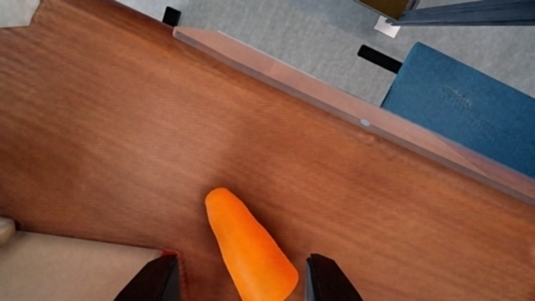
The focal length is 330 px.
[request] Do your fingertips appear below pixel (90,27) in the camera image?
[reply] yes
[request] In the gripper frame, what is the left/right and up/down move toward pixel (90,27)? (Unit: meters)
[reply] 0.068 meters left, 0.104 meters up
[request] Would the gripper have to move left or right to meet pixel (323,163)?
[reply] right
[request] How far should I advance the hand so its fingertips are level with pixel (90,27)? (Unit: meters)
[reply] ~0.031 meters
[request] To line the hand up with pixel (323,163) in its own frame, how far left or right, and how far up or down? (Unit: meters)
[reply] 0.038 meters right, 0.041 meters up
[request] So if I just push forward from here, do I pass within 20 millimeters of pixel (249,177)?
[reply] no
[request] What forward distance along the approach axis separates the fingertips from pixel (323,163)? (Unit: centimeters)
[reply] ~3.1 centimeters
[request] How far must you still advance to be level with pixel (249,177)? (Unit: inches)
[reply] ~1.4 inches
